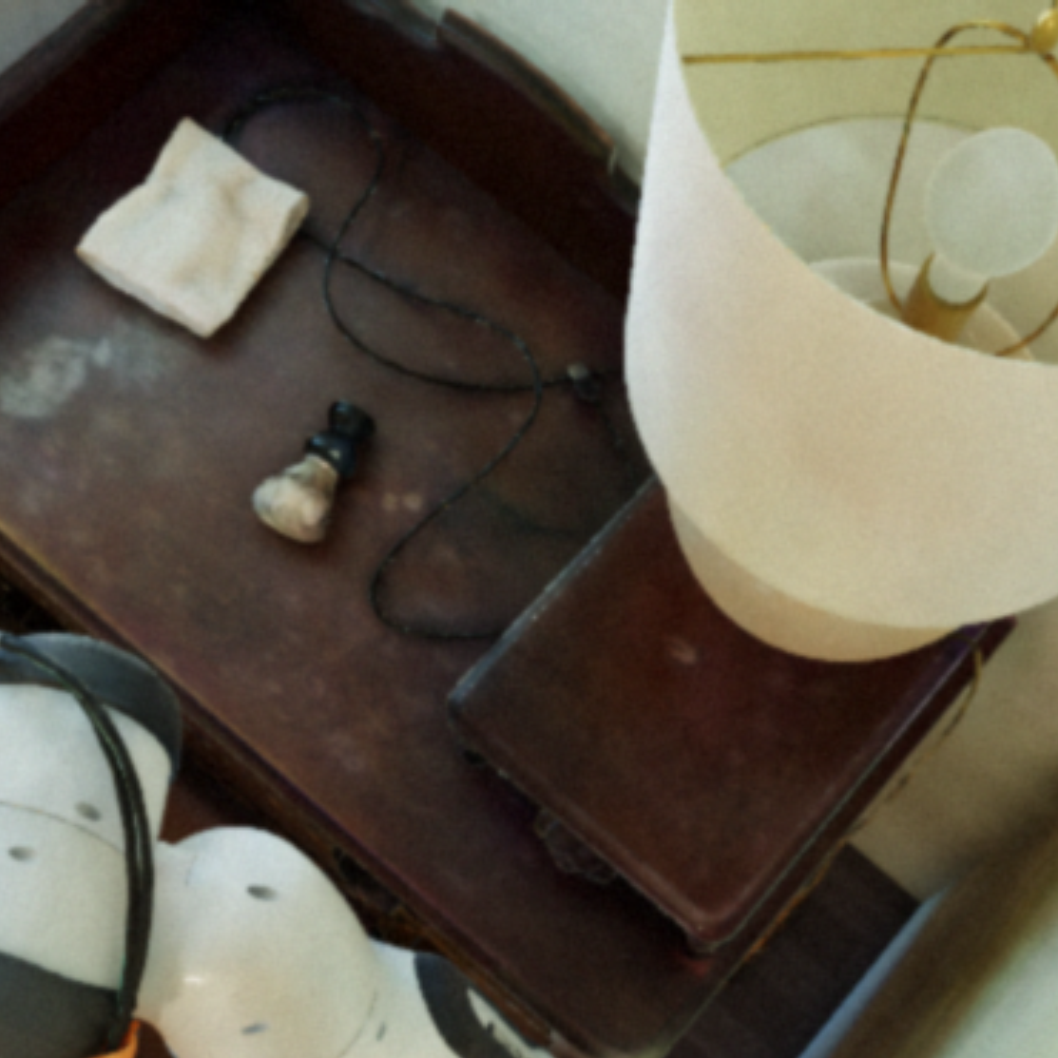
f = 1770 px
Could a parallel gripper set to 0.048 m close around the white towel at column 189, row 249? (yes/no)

No

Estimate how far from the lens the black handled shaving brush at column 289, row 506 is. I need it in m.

1.3 m

